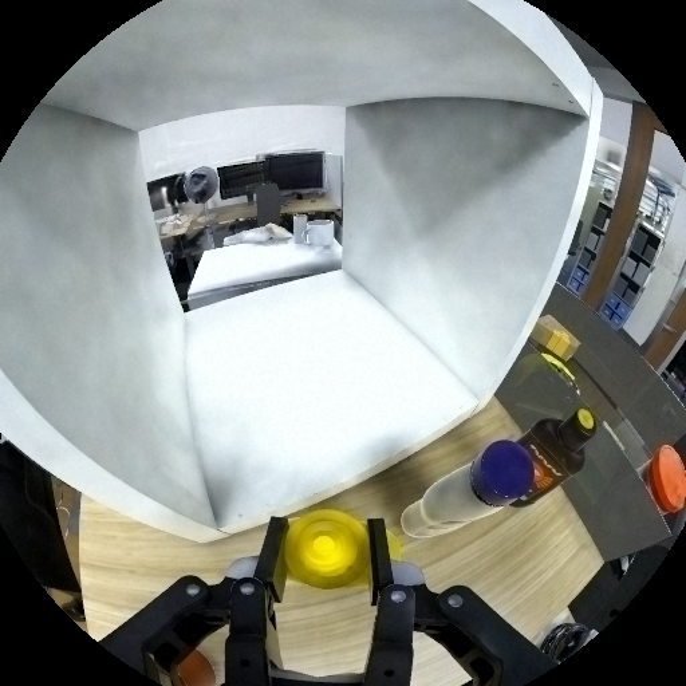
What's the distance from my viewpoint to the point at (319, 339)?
That's 39.2 centimeters.
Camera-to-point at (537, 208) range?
Around 16.7 centimeters.
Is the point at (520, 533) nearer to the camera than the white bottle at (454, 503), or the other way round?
That's the white bottle at (454, 503).
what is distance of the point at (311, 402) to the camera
The depth is 31.0 centimeters.
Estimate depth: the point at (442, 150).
22.8 centimeters.
